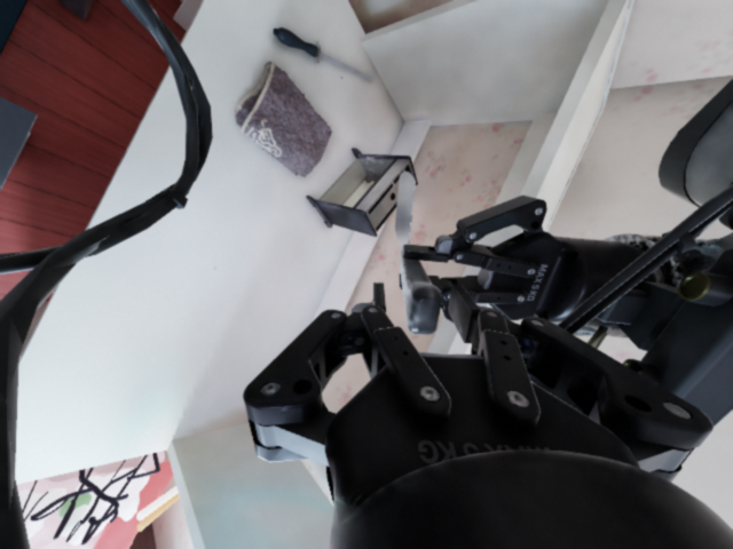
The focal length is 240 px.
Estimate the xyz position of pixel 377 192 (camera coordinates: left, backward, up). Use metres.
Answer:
(-0.026, -0.581, 0.198)

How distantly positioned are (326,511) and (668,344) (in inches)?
31.11

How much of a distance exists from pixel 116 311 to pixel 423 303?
1.968 feet

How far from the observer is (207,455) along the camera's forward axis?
2.016 ft

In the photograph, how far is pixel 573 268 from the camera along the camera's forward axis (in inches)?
7.13

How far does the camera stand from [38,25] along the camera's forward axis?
2.295 ft

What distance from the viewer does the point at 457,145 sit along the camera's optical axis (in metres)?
0.75

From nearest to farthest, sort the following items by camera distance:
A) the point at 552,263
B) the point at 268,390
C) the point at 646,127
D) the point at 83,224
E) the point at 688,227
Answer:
the point at 268,390 → the point at 688,227 → the point at 552,263 → the point at 646,127 → the point at 83,224

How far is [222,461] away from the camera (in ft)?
2.03

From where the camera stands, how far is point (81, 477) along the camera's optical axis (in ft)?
2.36

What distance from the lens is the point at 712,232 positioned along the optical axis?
417 mm

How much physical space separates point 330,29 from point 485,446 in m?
0.81

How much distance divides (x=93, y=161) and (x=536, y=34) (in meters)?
1.36

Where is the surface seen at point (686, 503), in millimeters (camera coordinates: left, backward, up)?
(-44, -33, -32)

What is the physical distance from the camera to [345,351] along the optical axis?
0.12m

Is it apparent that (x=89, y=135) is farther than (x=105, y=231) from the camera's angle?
Yes

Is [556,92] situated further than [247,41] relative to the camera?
Yes

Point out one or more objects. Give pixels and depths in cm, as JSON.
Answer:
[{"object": "grey purple towel", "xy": [282, 112], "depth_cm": 51.1}, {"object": "knife block", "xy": [364, 195], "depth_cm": 59.5}, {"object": "cleaver", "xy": [423, 323], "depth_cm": 14.4}, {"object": "sharpening steel", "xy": [286, 34], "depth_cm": 48.6}]
